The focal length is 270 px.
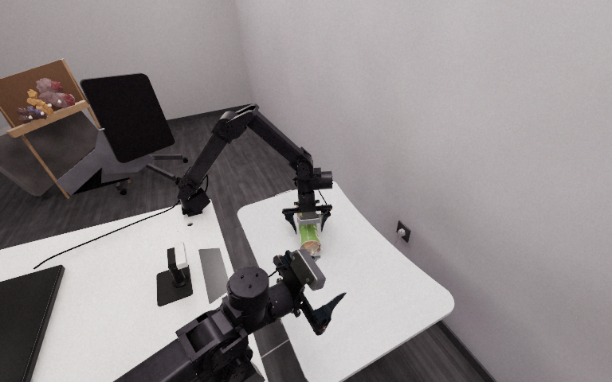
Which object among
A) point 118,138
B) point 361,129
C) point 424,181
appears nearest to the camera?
point 424,181

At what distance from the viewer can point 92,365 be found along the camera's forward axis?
0.57m

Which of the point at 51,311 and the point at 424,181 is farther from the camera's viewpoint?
the point at 424,181

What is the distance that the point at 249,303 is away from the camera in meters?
0.41

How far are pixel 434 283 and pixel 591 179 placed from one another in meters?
0.45

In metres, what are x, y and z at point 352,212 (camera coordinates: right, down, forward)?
(0.182, 0.083, 1.059)

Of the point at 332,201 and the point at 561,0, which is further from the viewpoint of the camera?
the point at 332,201

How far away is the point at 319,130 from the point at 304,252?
1620mm

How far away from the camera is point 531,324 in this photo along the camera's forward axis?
0.88 m

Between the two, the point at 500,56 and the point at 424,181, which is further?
the point at 424,181

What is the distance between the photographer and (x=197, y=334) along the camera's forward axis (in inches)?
16.11

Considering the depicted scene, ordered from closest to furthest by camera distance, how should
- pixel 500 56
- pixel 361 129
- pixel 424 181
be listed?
pixel 500 56, pixel 424 181, pixel 361 129

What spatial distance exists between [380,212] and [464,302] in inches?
23.04

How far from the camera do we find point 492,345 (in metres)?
1.05

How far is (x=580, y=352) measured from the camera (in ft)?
2.50

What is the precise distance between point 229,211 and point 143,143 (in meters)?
0.77

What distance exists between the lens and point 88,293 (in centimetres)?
70.7

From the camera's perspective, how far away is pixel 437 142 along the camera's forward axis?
1020mm

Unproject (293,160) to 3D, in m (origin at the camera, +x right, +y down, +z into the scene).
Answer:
(-0.038, -0.094, 0.833)

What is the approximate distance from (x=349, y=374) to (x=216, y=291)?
379 mm

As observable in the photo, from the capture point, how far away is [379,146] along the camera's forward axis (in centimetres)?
136.2

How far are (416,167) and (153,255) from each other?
1.04m

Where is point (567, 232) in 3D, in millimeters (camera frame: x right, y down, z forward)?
(684, 109, 707)
